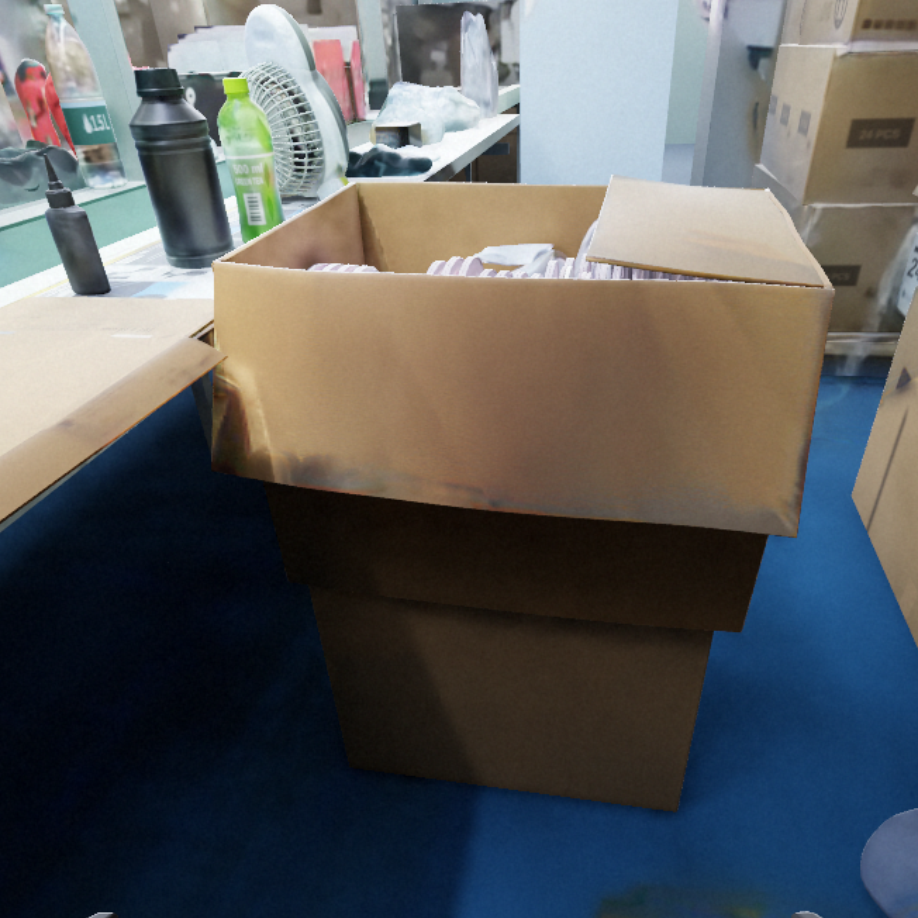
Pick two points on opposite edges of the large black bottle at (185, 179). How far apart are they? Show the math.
Physical size: about 8.8 cm
Endpoints: (147, 190), (218, 170)
Size in the image = sqrt((218 - 147)^2 + (190 - 170)^2) = 74 px
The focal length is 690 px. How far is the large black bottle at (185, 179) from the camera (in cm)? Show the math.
Distance = focal length * physical size / size in the image = 690 * 8.8 / 74 = 82.1 cm
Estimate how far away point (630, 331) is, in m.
0.617
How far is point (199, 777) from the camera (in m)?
1.169
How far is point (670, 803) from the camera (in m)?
1.071
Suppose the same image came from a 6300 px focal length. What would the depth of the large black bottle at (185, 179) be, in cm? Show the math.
Distance = focal length * physical size / size in the image = 6300 * 8.8 / 74 = 749.2 cm
